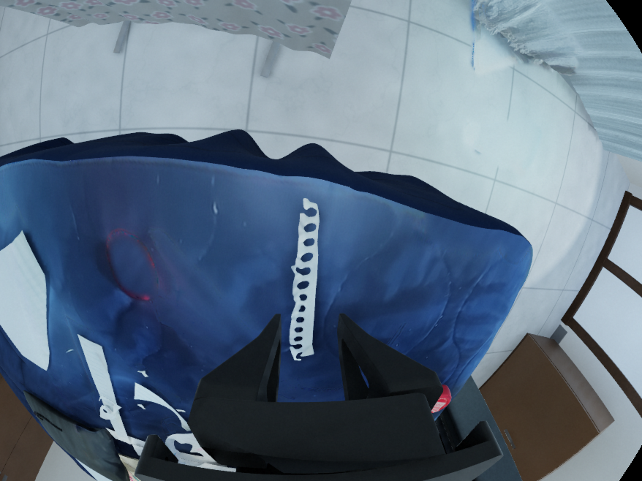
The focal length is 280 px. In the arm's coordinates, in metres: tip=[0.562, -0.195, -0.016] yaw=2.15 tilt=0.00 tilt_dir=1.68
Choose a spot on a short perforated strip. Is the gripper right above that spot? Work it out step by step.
Short perforated strip: at (313, 278)
Going straight down, the gripper lands at: (307, 296)
Error right in the image ≈ 0.003 m
Error up in the image ≈ 0.014 m
Image right, in the arm's axes = (cos(yaw), sin(yaw)) = (cos(2.15), sin(2.15)) = (-0.547, 0.837)
Image up, in the arm's axes = (-sin(yaw), cos(yaw)) = (-0.837, -0.547)
Move = error right · image right + error up · image up = 0.003 · (-0.547, 0.837) + 0.014 · (-0.837, -0.547) = (-0.013, -0.005) m
Target = tip + move = (0.562, -0.195) + (-0.013, -0.005) = (0.549, -0.200) m
Length of the move = √((-0.013)² + (-0.005)²) = 0.014 m
Lined up (within 0.02 m)? 0.014 < 0.02, so yes
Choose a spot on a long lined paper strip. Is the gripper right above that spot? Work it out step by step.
Long lined paper strip: at (92, 349)
Going straight down, the gripper lands at: (307, 296)
Error right in the image ≈ -0.205 m
Error up in the image ≈ -0.074 m
Image right, in the arm's axes = (cos(yaw), sin(yaw)) = (cos(2.15), sin(2.15)) = (-0.547, 0.837)
Image up, in the arm's axes = (-sin(yaw), cos(yaw)) = (-0.837, -0.547)
Move = error right · image right + error up · image up = -0.205 · (-0.547, 0.837) + (-0.074) · (-0.837, -0.547) = (0.174, -0.131) m
Target = tip + move = (0.562, -0.195) + (0.174, -0.131) = (0.736, -0.326) m
Length of the move = √(0.174² + (-0.131)²) = 0.218 m
Lined up (within 0.02 m)? 0.218 ≥ 0.02, so no
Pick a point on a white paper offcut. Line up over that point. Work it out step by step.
White paper offcut: at (11, 275)
Going straight down, the gripper lands at: (307, 296)
Error right in the image ≈ -0.291 m
Error up in the image ≈ 0.006 m
Image right, in the arm's axes = (cos(yaw), sin(yaw)) = (cos(2.15), sin(2.15)) = (-0.547, 0.837)
Image up, in the arm's axes = (-sin(yaw), cos(yaw)) = (-0.837, -0.547)
Move = error right · image right + error up · image up = -0.291 · (-0.547, 0.837) + 0.006 · (-0.837, -0.547) = (0.154, -0.247) m
Target = tip + move = (0.562, -0.195) + (0.154, -0.247) = (0.716, -0.442) m
Length of the move = √(0.154² + (-0.247)²) = 0.291 m
Lined up before moving (within 0.02 m)? 0.291 ≥ 0.02, so no
